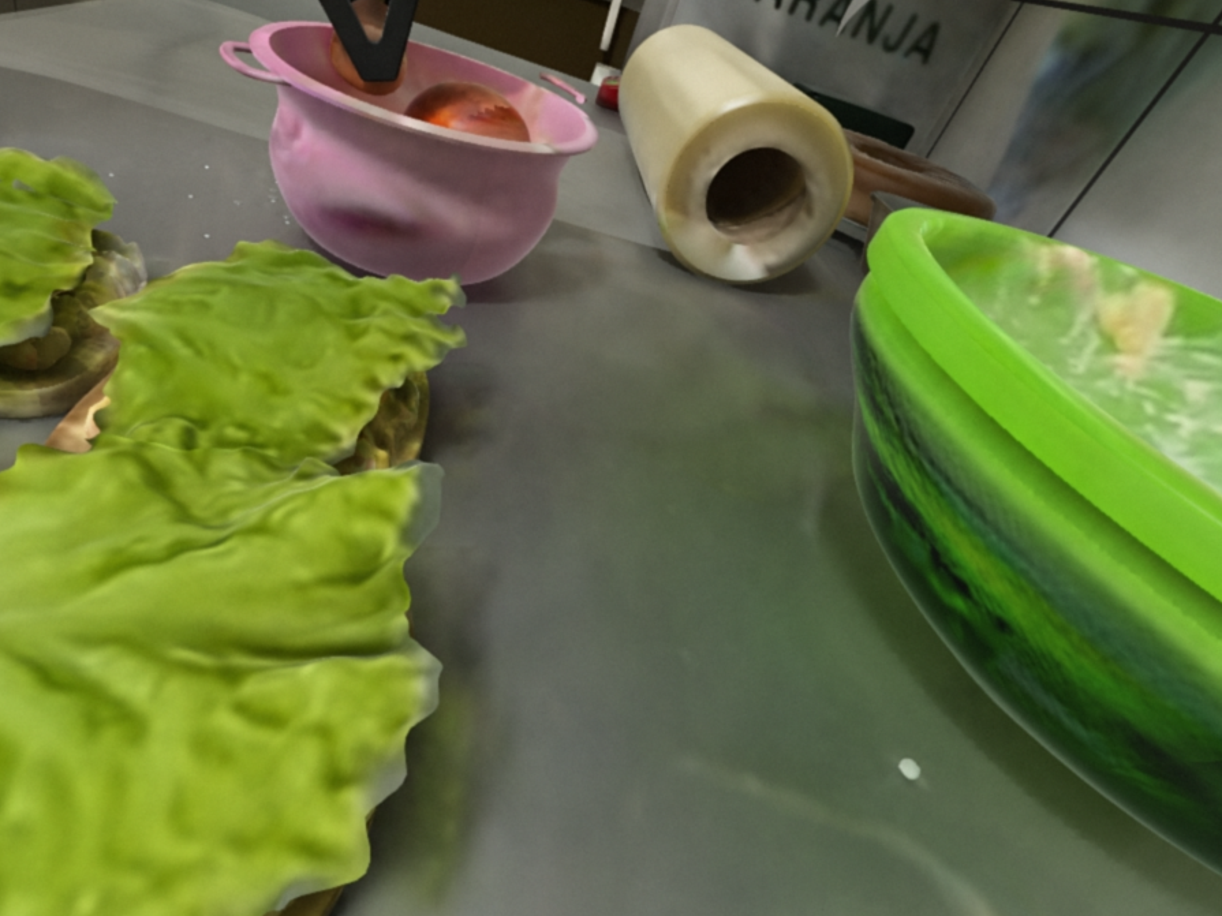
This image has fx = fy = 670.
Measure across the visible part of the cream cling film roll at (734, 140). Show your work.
Physical size: about 11.9 cm
Endpoints: (665, 242), (778, 76)
Size in the image = sqrt((778 - 665)^2 + (242 - 76)^2) = 201 px
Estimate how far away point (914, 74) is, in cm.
90.5
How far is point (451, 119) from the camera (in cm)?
30.1
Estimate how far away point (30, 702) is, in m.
0.099
